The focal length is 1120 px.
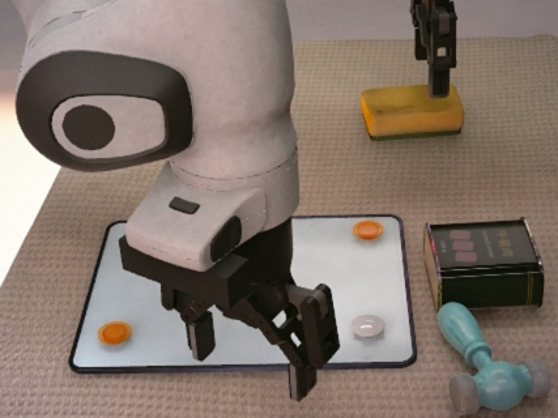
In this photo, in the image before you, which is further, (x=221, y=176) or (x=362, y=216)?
(x=362, y=216)

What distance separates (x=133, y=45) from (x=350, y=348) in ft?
1.276

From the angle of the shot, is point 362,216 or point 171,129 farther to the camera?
point 362,216

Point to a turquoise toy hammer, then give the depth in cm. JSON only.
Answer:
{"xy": [502, 387], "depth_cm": 87.7}

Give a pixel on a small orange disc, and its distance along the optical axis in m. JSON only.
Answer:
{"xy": [118, 332], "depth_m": 0.987}

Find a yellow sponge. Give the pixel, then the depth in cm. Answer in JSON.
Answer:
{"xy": [393, 118], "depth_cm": 124.3}

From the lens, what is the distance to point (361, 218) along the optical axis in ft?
3.699

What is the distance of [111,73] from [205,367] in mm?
353

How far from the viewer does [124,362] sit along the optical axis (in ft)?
3.169

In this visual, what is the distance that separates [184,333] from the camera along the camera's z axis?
39.11 inches

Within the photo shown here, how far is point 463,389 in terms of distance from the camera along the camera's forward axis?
87.4 centimetres

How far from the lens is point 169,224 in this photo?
72.5 cm

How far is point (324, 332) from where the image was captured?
0.802m

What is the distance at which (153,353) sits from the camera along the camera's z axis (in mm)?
974

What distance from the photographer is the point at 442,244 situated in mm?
1010

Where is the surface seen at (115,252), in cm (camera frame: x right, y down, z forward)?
(-16.1, 4.3, 110.2)

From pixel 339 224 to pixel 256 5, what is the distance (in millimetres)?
472

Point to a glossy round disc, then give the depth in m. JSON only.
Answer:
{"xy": [365, 329], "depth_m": 0.969}

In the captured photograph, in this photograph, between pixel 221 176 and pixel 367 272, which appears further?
pixel 367 272

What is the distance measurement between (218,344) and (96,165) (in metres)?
0.317

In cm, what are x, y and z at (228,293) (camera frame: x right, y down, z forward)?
(-3.3, 5.4, 72.2)
